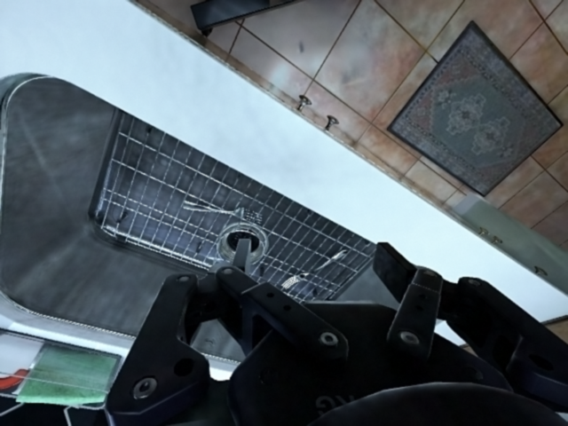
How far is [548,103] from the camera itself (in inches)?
45.68

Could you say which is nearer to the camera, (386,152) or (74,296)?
(74,296)

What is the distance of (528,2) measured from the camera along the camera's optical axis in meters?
0.950

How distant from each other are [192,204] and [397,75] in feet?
3.451

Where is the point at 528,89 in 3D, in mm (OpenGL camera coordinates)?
(1142, 578, -1115)

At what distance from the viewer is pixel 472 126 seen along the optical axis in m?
1.187

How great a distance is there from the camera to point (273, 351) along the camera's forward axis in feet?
0.245

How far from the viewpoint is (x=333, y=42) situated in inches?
38.25

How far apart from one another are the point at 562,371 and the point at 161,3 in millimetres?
1261

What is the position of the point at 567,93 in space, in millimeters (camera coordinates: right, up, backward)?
(1359, 572, -1143)

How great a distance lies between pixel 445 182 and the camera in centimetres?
134.8

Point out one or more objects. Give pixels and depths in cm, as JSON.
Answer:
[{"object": "steel fork", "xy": [339, 255], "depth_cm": 64.8}, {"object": "floor mat", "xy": [486, 113], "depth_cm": 115.8}, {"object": "utensil", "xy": [194, 206], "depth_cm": 53.6}, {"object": "sink bottom grid", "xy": [97, 219], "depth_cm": 54.3}, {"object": "green sponge", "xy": [58, 393], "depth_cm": 36.3}]

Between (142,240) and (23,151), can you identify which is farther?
(142,240)

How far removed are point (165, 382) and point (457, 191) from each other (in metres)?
1.689

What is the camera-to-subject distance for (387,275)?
14.7cm

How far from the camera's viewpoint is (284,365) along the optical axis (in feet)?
0.231

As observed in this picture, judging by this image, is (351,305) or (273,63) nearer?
(351,305)

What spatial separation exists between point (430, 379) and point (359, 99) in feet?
3.962
